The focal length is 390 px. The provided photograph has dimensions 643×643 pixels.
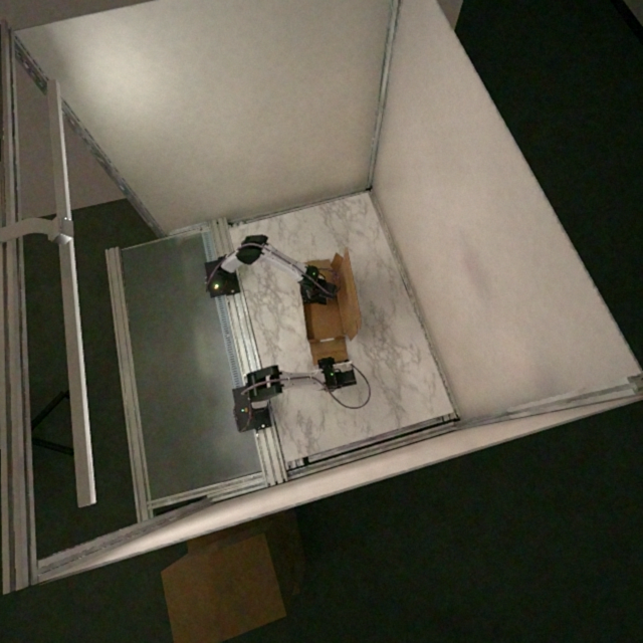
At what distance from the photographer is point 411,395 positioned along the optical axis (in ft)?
5.316

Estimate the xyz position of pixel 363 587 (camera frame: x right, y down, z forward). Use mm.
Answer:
(221, 1410, 2085)

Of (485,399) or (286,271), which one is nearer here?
(485,399)

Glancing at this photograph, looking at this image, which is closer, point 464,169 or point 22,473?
point 22,473

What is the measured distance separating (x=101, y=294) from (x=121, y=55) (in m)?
1.885

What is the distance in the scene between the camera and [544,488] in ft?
7.280

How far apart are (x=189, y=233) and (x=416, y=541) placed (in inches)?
79.14

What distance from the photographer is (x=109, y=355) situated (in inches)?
99.30

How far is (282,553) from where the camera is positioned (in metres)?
1.688

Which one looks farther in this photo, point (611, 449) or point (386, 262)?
point (611, 449)

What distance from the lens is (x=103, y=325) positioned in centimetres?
258.9

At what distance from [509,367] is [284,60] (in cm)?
117.8

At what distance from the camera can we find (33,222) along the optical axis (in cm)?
75.9

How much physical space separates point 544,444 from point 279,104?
2261 mm

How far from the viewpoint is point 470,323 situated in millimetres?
1294

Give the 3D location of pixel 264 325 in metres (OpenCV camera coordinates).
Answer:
(-0.250, 0.015, 1.731)

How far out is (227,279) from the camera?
1783 mm

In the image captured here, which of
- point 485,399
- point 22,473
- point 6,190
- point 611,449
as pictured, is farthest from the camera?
point 611,449

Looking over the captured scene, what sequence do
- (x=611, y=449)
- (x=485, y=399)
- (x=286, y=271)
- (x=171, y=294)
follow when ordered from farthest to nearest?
(x=611, y=449) > (x=171, y=294) > (x=286, y=271) > (x=485, y=399)

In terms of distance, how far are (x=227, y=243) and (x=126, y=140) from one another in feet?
1.999

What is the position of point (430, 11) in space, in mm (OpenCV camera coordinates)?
(285, -812, 1029)

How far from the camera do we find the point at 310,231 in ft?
6.157

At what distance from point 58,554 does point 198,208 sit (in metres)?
1.466
